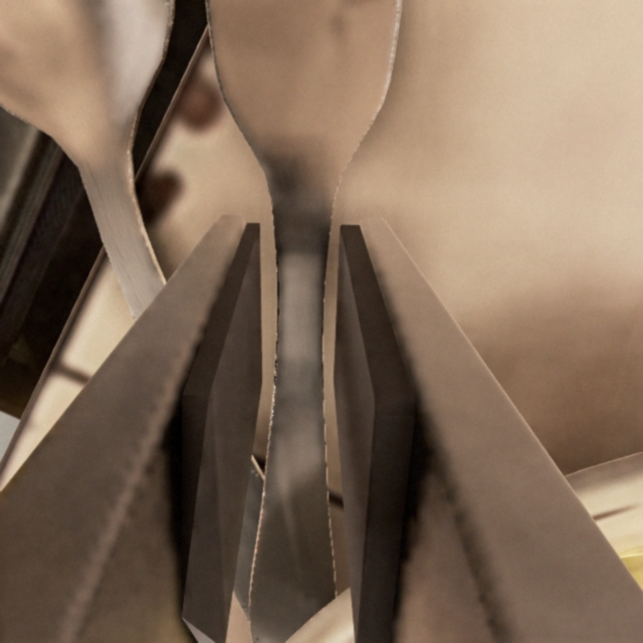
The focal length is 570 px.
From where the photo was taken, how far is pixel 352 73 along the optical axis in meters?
0.077

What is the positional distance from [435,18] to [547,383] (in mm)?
76

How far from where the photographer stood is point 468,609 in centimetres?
2.8

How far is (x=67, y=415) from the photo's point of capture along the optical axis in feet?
0.124

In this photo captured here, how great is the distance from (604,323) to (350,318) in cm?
7.7

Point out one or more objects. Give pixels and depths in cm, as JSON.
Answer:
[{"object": "silver fork", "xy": [304, 51], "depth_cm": 7.6}]

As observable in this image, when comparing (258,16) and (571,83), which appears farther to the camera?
(571,83)

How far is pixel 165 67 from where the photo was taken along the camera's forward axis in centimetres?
29.7

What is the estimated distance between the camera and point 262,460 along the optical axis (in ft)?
0.430

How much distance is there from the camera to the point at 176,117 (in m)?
0.102

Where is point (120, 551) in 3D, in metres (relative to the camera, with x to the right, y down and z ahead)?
(-0.010, 0.012, 0.029)

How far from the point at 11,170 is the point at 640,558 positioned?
222 millimetres

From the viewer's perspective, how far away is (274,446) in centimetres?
10.1

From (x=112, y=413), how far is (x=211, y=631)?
2.4cm

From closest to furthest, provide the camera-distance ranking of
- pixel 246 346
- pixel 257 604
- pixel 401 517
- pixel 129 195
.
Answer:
pixel 401 517, pixel 246 346, pixel 129 195, pixel 257 604

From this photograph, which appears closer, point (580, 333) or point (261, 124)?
point (261, 124)

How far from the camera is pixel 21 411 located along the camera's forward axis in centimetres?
37.5

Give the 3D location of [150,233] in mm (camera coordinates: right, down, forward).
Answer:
(-33, -17, 110)
